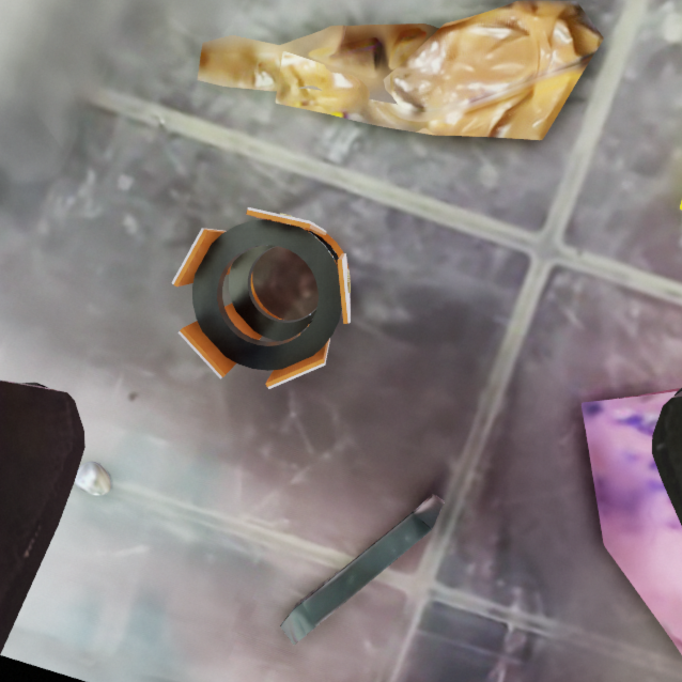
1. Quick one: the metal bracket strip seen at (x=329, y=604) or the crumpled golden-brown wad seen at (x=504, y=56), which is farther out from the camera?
The metal bracket strip.
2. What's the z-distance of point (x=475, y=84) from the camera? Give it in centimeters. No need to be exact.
24 cm.
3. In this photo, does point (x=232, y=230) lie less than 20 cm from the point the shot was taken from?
Yes.
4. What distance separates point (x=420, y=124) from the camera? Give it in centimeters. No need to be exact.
25 cm.
